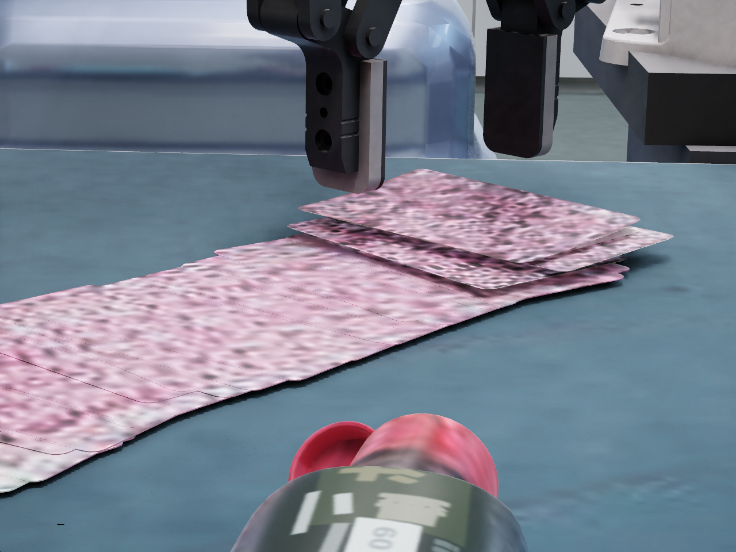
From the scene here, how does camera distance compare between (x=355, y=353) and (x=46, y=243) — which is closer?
(x=355, y=353)

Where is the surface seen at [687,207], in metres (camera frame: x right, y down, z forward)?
(0.102, -0.022, 0.713)

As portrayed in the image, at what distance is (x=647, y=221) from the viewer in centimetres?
69.3

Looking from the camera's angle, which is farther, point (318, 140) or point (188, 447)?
point (318, 140)

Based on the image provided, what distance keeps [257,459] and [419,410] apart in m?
0.050

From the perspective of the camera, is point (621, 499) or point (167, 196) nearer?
point (621, 499)

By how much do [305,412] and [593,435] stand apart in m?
0.065

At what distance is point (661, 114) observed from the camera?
0.813 m

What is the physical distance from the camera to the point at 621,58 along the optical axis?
857 mm

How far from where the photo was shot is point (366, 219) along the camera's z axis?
65.2 centimetres

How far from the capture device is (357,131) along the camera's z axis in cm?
61.9

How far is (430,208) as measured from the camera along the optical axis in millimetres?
664

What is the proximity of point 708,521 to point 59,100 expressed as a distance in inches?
20.75

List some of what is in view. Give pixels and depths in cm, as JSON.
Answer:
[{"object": "pink card", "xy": [429, 208], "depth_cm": 66.4}, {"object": "pink speckled strip", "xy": [160, 346], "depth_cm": 54.8}]

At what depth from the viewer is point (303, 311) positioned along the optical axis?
22.86 inches

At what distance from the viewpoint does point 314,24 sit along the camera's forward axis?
591 mm

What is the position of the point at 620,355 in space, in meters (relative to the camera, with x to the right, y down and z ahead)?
(0.063, 0.020, 0.557)

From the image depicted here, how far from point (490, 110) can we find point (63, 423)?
0.234 m
